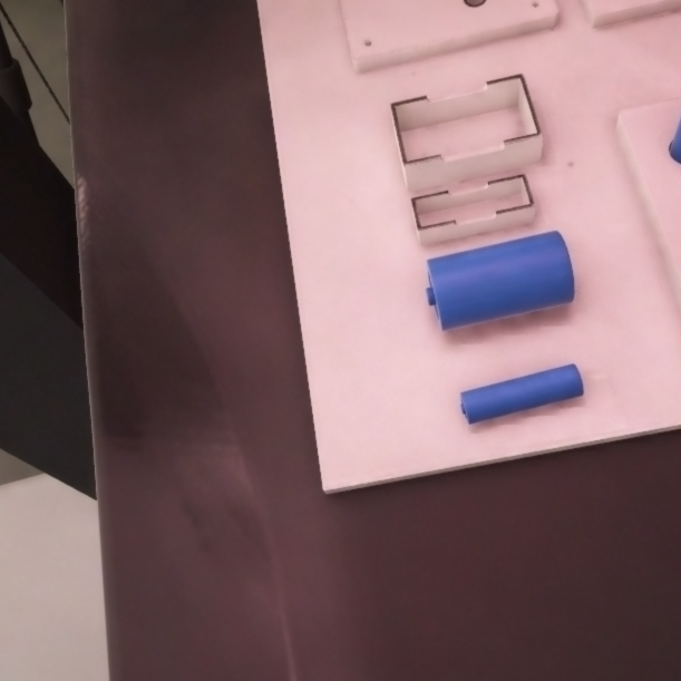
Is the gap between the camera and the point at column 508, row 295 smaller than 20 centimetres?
No.
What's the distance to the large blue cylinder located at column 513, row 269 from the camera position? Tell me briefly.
I'd estimate 33.6 centimetres.
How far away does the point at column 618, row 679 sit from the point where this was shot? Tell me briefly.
The camera is 30.0 centimetres from the point at column 618, row 679.
